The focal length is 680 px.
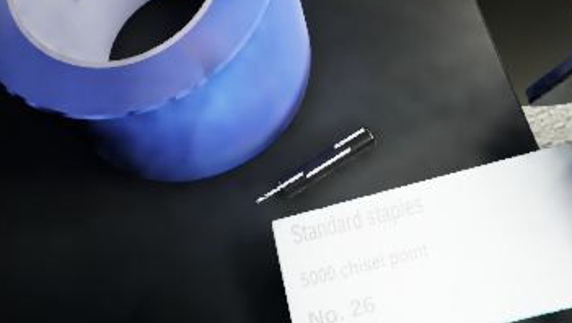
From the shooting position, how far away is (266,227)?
27.9 cm

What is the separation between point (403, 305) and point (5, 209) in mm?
182

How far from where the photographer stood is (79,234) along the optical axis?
0.962 ft

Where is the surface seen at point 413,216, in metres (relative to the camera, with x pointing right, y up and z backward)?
(0.042, -0.018, -0.223)

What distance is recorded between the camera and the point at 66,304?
28.6 cm

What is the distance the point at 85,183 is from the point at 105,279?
0.141 ft

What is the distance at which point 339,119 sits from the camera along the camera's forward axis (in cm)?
28.5

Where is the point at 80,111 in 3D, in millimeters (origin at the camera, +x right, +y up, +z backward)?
(-64, 15, -220)

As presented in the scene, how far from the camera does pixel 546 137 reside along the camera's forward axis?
744mm

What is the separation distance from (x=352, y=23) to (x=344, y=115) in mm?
41

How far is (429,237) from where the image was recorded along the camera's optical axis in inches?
8.68

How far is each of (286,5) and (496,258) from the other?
0.361 feet

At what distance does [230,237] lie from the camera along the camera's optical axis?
280 millimetres

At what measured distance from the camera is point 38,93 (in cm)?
22.5

